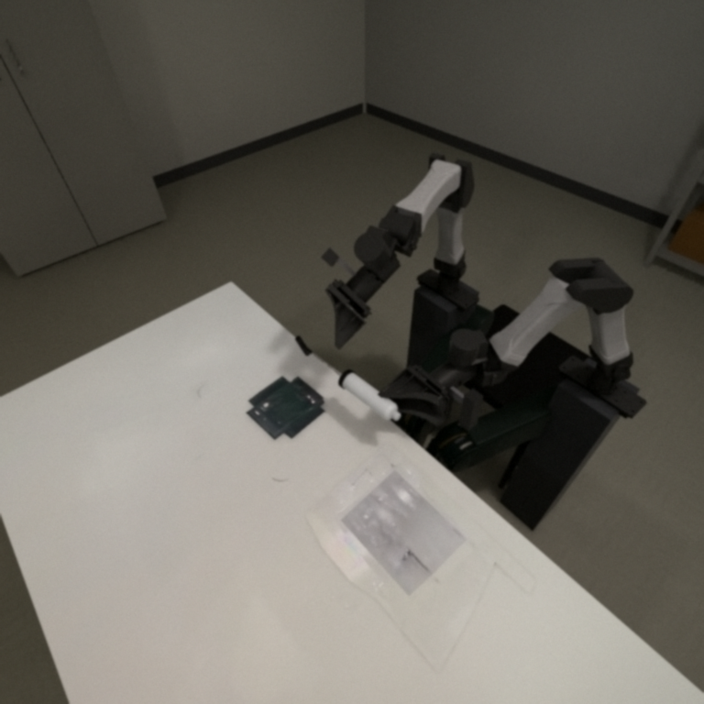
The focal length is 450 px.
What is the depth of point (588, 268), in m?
0.832
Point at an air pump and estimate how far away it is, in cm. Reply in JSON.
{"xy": [372, 402], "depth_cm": 88.2}
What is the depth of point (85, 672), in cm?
69.2
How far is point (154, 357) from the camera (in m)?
1.133
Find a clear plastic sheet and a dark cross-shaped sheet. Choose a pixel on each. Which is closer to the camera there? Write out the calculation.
Clear plastic sheet: at (381, 520), depth ~ 84.0 cm
Dark cross-shaped sheet: at (299, 400), depth ~ 103.0 cm
Compare the depths: 84.0 < 103.0
Closer to the camera: clear plastic sheet
